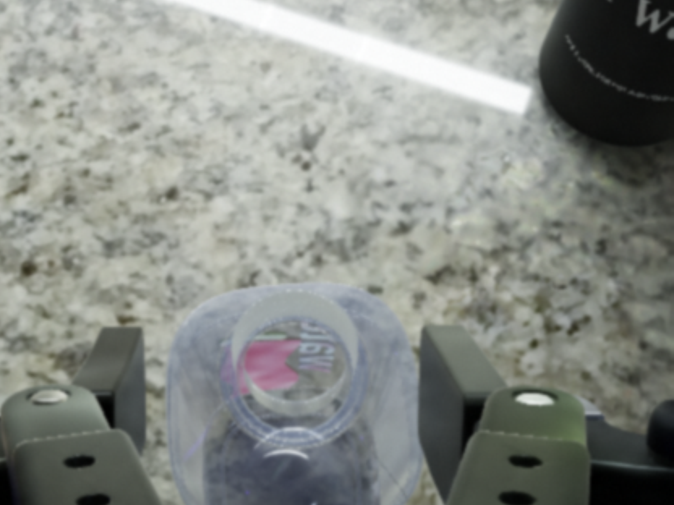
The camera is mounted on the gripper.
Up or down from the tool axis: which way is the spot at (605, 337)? down
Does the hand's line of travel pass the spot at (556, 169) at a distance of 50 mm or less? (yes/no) No.
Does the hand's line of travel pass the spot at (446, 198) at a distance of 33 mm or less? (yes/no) No.
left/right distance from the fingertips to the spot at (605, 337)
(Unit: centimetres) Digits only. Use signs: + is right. +12.9
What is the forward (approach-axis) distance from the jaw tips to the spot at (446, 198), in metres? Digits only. 0.230
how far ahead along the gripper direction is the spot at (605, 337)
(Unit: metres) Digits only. 0.196
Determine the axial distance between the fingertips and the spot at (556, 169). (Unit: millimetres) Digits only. 236
